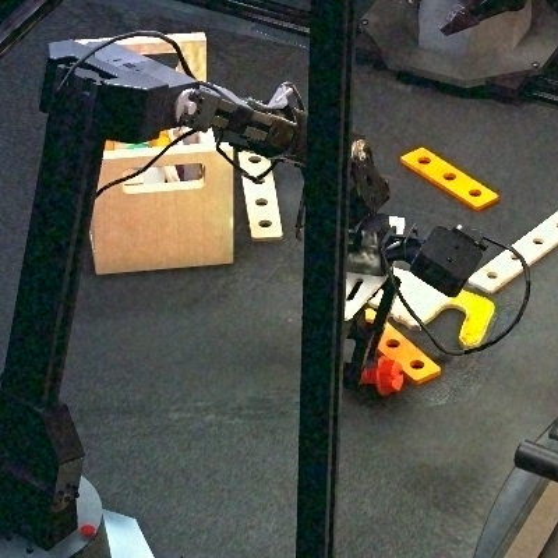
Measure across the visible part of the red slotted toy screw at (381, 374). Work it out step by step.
Actual size ≈ 3.4 cm
Opposite edges: (366, 368), (402, 383)
Size in the image = √((402 - 366)² + (383 - 368)²) = 39 px
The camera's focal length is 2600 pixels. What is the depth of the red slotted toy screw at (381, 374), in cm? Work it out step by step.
Depth = focal length · actual size / size in the image = 2600 · 3.4 / 39 = 226.7 cm
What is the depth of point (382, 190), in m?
2.162
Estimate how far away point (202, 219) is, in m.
2.365
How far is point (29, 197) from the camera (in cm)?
247.1
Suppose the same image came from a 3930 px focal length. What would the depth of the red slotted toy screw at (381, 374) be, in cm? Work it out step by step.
Depth = focal length · actual size / size in the image = 3930 · 3.4 / 39 = 342.6 cm
